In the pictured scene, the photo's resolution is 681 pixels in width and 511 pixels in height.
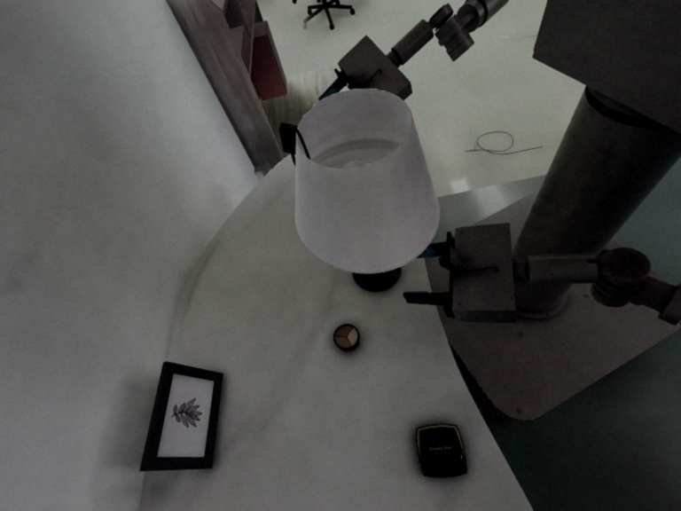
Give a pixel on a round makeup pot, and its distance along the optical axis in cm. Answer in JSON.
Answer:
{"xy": [349, 335], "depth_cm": 62.5}

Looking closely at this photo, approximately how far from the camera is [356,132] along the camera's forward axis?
1.701 ft

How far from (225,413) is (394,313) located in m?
0.360

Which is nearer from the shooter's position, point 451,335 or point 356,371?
point 356,371

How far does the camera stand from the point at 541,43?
49.1 centimetres

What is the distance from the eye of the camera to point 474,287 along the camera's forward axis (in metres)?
0.497

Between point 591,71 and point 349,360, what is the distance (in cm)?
56.6

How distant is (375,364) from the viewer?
23.92 inches

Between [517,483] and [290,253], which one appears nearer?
[517,483]

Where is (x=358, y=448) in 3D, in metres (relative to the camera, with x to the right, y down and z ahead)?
(0.029, 0.310, 0.542)

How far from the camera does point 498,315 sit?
477 millimetres

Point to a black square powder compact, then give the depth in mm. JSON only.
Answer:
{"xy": [437, 447], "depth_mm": 503}

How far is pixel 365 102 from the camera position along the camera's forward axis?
0.456 metres

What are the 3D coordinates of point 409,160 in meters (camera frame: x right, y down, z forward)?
(0.080, -0.111, 0.390)

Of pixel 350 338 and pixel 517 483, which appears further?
pixel 350 338

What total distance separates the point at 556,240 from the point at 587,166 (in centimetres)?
18.8

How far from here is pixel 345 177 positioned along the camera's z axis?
375 millimetres

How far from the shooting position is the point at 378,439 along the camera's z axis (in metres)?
0.543

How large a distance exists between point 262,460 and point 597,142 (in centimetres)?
71.8

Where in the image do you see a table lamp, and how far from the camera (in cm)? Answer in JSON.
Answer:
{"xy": [342, 231], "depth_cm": 43.7}
